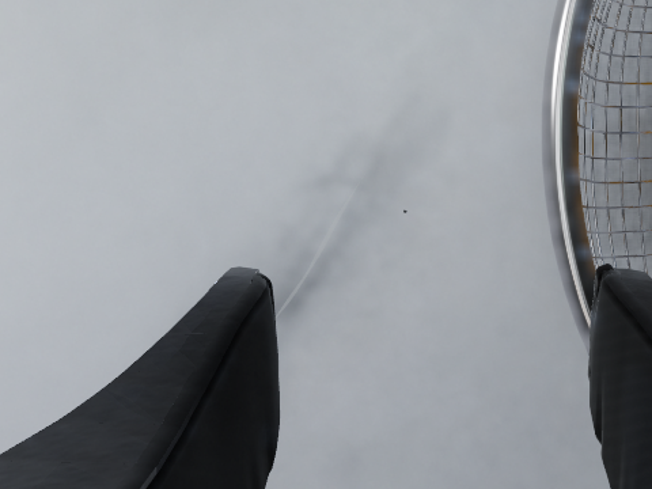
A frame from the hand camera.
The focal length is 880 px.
Q1. What is the distance between the camera and the spot at pixel x=409, y=296? (Unit: inches)
A1. 9.1 inches.

Q2. What's the distance to the spot at pixel x=154, y=69 from the camera position? (Unit: inches)
A2. 8.8 inches.

Q3. So how far away from us is the spot at pixel x=579, y=15 in this picture? (Unit: inches)
A3. 6.4 inches.

Q4. Give the depth of the spot at pixel x=250, y=243 relative to the camera. (Unit: inches)
A4. 9.0 inches.

Q5. how far between the spot at pixel x=250, y=243 and the spot at pixel x=196, y=433
(Unit: inches)
A5. 5.6 inches.

Q6. How distant is the spot at pixel x=154, y=69 from the spot at pixel x=409, y=296? (Unit: inches)
A6. 3.5 inches.

Q7. distance from the spot at pixel x=99, y=383 to the spot at pixel x=579, y=15? (Unit: inches)
A7. 5.6 inches.

Q8. whats closer to the camera the spot at pixel x=99, y=383 or the spot at pixel x=635, y=486
A8. The spot at pixel x=635, y=486.

